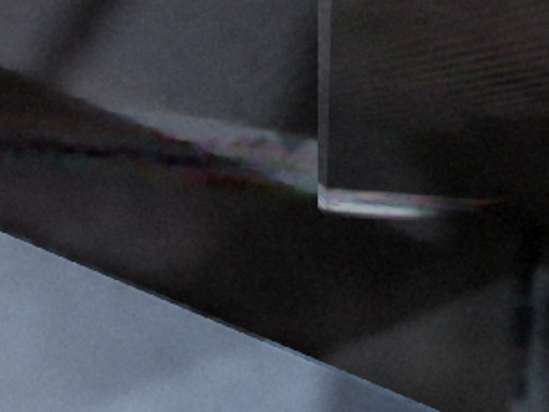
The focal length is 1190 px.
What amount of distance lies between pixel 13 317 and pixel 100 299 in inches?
0.41

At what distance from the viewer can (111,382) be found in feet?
0.47

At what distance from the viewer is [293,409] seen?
0.14 metres

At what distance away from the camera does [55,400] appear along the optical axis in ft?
0.47

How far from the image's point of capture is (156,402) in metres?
0.14

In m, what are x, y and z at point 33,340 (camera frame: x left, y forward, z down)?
(0.029, 0.146, 0.016)

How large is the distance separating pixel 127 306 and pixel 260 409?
2.1cm

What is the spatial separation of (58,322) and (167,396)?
0.02 m

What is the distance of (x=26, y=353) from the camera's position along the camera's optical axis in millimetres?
146

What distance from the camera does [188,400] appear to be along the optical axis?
0.14 metres

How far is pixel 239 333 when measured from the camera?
146mm

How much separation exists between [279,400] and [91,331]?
24 millimetres

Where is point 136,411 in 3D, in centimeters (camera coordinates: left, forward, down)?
(1.6, 14.3, 2.4)

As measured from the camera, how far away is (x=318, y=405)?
0.14 metres

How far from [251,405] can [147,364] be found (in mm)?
14

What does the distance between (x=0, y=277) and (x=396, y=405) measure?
0.165ft

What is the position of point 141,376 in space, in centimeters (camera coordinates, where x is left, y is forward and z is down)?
(1.6, 14.4, 2.0)

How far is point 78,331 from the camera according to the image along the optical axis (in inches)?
5.75
